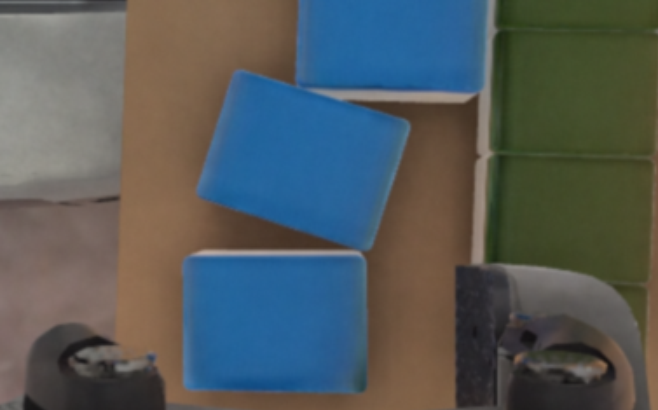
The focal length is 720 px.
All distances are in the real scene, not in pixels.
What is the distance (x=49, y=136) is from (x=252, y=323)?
0.47m

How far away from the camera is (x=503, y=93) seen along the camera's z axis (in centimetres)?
16.7

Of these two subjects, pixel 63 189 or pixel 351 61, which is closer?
pixel 351 61

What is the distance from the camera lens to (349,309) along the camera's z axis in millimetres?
164

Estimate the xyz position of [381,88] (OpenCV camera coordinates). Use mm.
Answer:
(12, -27, 165)

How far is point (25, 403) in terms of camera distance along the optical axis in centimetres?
7.4

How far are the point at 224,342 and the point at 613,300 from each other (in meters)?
0.09

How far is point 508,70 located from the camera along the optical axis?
167mm

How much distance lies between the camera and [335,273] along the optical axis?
164 millimetres

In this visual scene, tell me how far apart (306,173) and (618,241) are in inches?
2.81

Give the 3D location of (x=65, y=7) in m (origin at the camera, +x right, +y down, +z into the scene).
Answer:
(-0.212, -0.159, 0.558)

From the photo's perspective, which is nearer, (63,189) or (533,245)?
(533,245)

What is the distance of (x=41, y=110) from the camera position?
0.56 metres

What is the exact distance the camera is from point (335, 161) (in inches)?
6.46

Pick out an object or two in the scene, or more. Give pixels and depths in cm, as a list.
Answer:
- blue row tile (276,316): 16.4 cm

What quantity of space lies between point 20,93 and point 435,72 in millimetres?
486

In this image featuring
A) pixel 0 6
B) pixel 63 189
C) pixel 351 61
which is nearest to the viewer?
pixel 351 61

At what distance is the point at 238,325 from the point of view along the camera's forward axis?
6.47 inches
